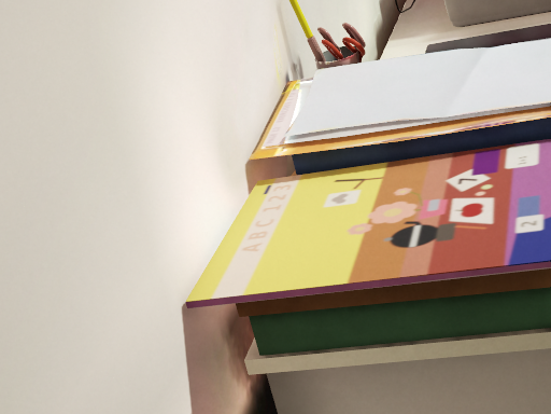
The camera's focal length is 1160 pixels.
Query: What is the Euclidean distance between the spot at (454,188) and the yellow pen at (312,43)?
Result: Approximately 392 millimetres.
Query: Estimate the distance from the camera to the red scissors at (345,39).
Result: Approximately 1363 millimetres.
Query: Which is further off, the paper sheet at (342,132) or the yellow pen at (312,43)?
Result: The yellow pen.
Query: Is the spot at (349,380) farther from the camera than the white paper sheets at (423,82), or is it the other way around?
Result: The white paper sheets at (423,82).
Query: Camera-to-spot at (454,188) range?
Result: Approximately 1044 millimetres.
Query: Need depth of the spot at (383,126) from the camera.
Result: Approximately 1153 millimetres.
